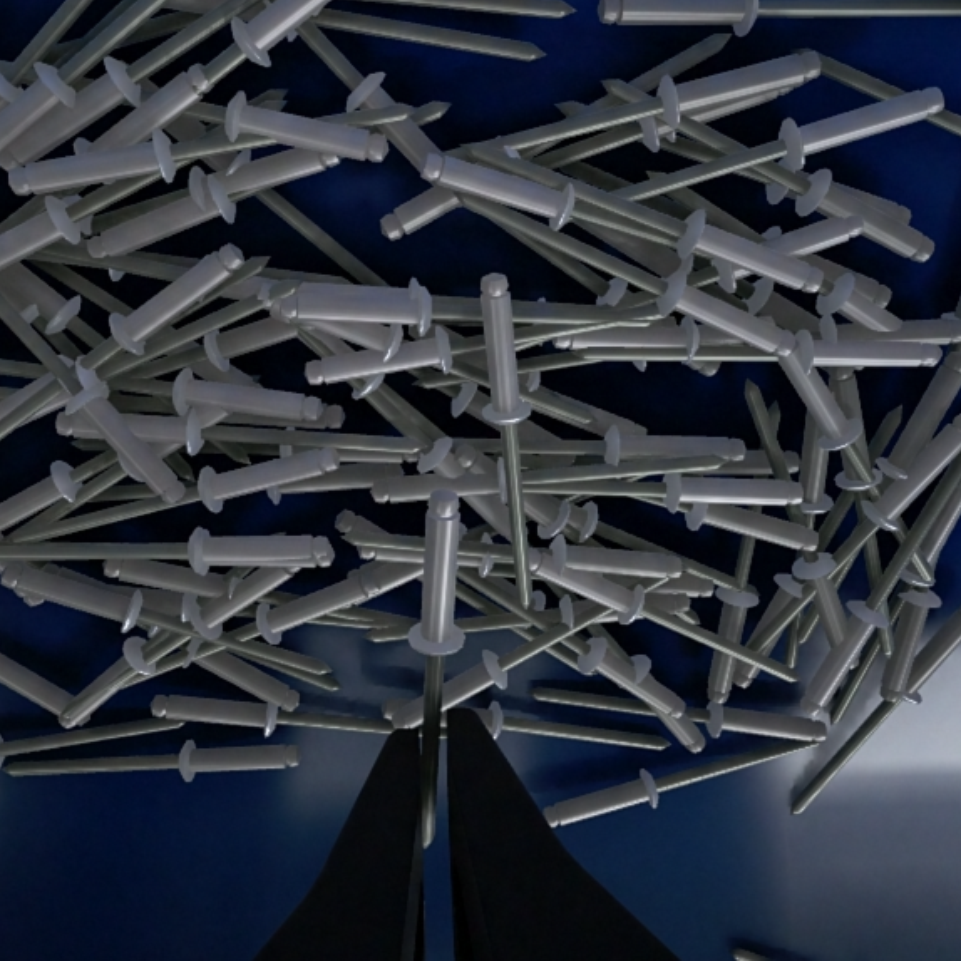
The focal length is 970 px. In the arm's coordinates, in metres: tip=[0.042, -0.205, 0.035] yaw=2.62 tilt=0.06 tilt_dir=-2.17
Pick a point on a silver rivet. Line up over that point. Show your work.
Silver rivet: pixel (126, 151)
Where the gripper would land: (427, 630)
Gap right in the image ≈ -0.033 m
Gap up in the image ≈ 0.067 m
Image right, in the arm's axes = (cos(yaw), sin(yaw)) = (cos(2.62), sin(2.62)) = (-0.867, 0.498)
Image up, in the arm's axes = (-sin(yaw), cos(yaw)) = (-0.498, -0.867)
Move = gap right * image right + gap up * image up = -0.033 * (-0.867, 0.498) + 0.067 * (-0.498, -0.867) = (-0.005, -0.075) m
New position = tip + move = (0.042, -0.205) + (-0.005, -0.075) = (0.037, -0.280) m
Distance to move = sqrt((-0.005)^2 + (-0.075)^2) = 0.075 m
Lined up before the move (within 0.02 m)? 0.075 >= 0.02, so no
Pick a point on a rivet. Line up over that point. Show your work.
Rivet: pixel (158, 610)
Where the gripper would land: (427, 630)
Gap right in the image ≈ -0.037 m
Gap up in the image ≈ 0.005 m
Image right, in the arm's axes = (cos(yaw), sin(yaw)) = (cos(2.62), sin(2.62)) = (-0.867, 0.498)
Image up, in the arm's axes = (-sin(yaw), cos(yaw)) = (-0.498, -0.867)
Move = gap right * image right + gap up * image up = -0.037 * (-0.867, 0.498) + 0.005 * (-0.498, -0.867) = (0.030, -0.023) m
New position = tip + move = (0.042, -0.205) + (0.030, -0.023) = (0.072, -0.228) m
Distance to move = sqrt(0.030^2 + (-0.023)^2) = 0.038 m
Lined up before the move (within 0.02 m)? 0.038 >= 0.02, so no
